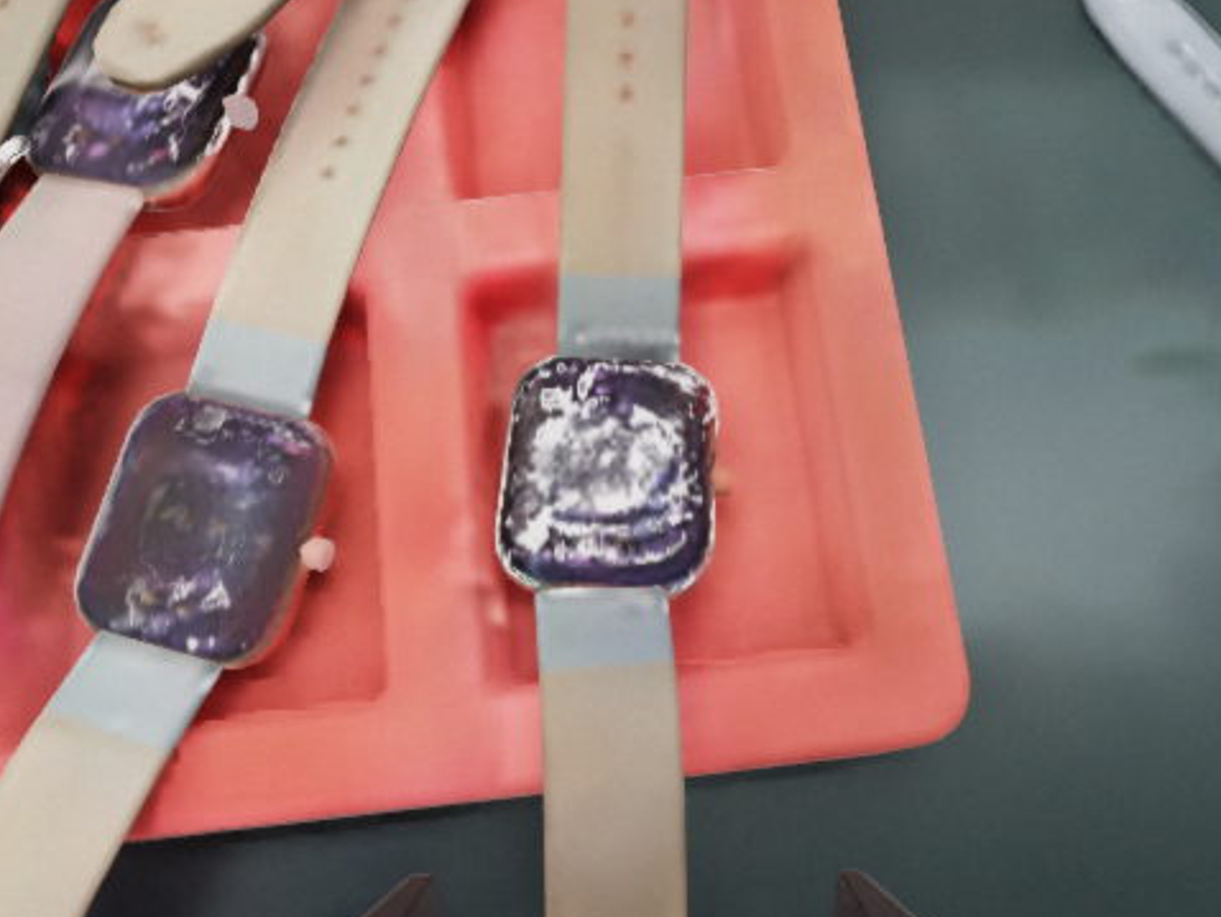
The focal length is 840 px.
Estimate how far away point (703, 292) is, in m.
0.153
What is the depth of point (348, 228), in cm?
14.2
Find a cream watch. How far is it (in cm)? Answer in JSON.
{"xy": [647, 484], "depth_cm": 13.3}
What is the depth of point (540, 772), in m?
0.125
